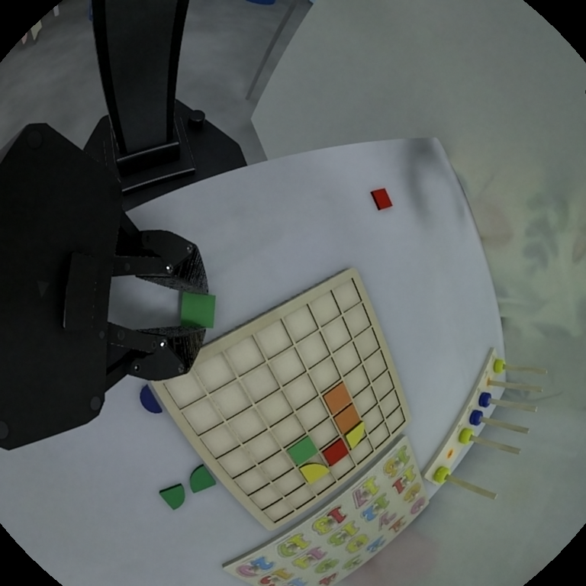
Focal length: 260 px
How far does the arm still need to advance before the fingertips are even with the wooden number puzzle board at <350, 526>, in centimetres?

8.6 cm ahead.

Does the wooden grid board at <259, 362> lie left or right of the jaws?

I'd say right.

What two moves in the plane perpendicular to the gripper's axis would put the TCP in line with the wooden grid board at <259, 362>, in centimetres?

It's 3.8 cm to the right and 4.5 cm down in the gripper's frame.

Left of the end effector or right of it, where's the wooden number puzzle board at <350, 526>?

The wooden number puzzle board at <350, 526>? right.

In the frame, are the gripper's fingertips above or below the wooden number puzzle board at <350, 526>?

The gripper's fingertips appear above the wooden number puzzle board at <350, 526> in the frame.

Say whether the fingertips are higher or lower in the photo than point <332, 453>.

In the photo, the fingertips appear higher than point <332, 453>.

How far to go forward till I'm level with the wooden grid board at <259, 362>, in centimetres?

3.6 cm or so.

